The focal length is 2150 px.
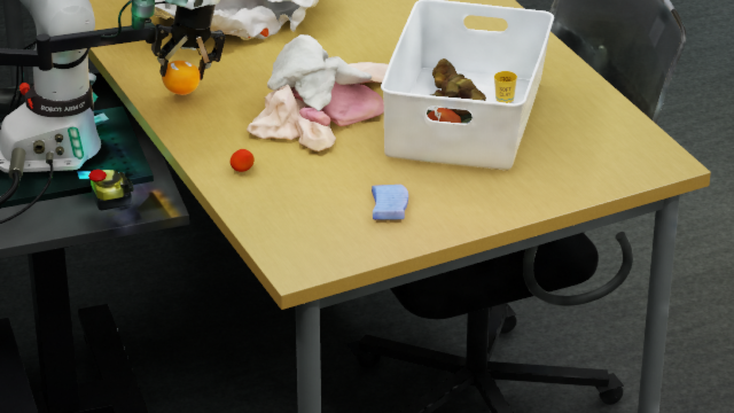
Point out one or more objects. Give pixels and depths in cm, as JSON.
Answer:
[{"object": "orange fruit", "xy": [181, 77], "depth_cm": 430.2}, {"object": "chair", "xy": [494, 280], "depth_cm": 443.4}, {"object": "blue sponge", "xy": [385, 197], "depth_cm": 404.9}, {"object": "light grey cloth", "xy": [306, 68], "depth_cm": 424.6}, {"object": "pale pink cloth", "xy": [278, 125], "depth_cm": 424.3}, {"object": "white plastic bin", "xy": [408, 87], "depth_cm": 437.1}]

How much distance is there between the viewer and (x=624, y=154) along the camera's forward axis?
420.1 cm

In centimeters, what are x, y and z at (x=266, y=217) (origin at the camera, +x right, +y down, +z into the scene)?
(-18.8, 2.0, 402.0)

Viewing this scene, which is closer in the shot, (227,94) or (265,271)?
(265,271)

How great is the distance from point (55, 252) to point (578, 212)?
1.163m

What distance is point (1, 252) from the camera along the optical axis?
13.675 ft

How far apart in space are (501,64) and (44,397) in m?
1.283

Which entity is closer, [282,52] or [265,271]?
[265,271]

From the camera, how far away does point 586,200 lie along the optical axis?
4.067 metres

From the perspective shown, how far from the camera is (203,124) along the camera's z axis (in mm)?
4293

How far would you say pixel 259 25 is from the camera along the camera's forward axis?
4567mm

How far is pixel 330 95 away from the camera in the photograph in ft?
13.959

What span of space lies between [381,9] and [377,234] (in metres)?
0.860

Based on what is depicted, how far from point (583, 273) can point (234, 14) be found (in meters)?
0.936

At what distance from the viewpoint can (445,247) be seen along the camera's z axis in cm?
393.9

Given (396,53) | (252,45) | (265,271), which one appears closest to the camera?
(265,271)

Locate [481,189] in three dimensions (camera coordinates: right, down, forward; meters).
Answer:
(0.218, -0.032, 4.097)

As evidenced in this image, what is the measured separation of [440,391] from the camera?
4.772 m
